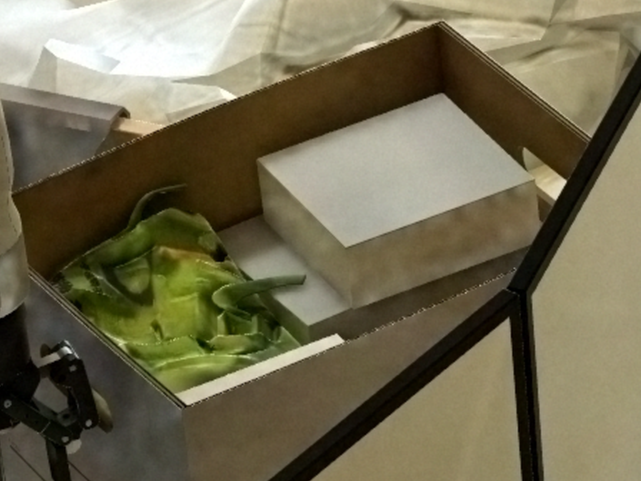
**Question:** Does the camera see the spot at (540, 315) from a shorter distance than the flat white box at (411, 185)?
**Answer:** yes

**Question:** The spot at (252, 89) is it farther from camera than the spot at (72, 211)?
**Answer:** yes

**Question:** Can you tell how far the spot at (29, 56) is from the camera?
**Answer:** 6.05 m

**Question:** Compute the depth of the spot at (102, 305) in camera coordinates.
**Answer:** 4.90 m

**Question:** Need depth of the spot at (638, 234) from the camera.
**Answer:** 4.33 m

